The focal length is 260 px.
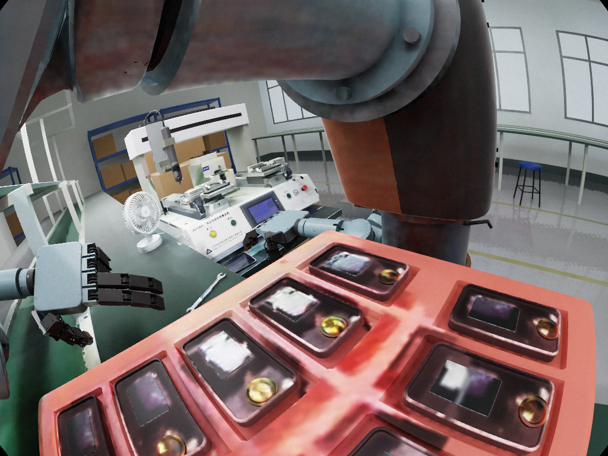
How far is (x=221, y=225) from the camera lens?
726 mm

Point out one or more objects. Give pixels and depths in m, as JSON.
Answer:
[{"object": "white machine", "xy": [251, 181], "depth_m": 0.959}]

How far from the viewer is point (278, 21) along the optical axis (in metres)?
0.07

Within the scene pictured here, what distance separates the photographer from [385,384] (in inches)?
4.99

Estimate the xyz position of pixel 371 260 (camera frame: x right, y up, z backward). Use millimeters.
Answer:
(66, -32, -243)

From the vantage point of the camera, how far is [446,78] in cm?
15.0

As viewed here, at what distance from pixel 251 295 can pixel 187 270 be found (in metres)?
0.41

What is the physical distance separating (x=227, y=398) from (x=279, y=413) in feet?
0.11

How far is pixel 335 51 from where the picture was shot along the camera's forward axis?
0.10m

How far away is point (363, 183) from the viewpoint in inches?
10.69

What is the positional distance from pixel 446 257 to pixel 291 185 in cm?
69.7

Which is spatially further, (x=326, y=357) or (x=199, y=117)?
(x=199, y=117)

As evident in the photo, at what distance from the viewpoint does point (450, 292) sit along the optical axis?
0.18 metres

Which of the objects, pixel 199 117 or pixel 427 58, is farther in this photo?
pixel 199 117

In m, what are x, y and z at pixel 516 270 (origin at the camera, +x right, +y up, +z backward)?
(1.491, -0.298, -1.361)

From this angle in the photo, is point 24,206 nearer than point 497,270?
Yes

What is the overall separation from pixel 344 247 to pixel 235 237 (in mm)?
527

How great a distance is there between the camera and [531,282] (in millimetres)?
1214
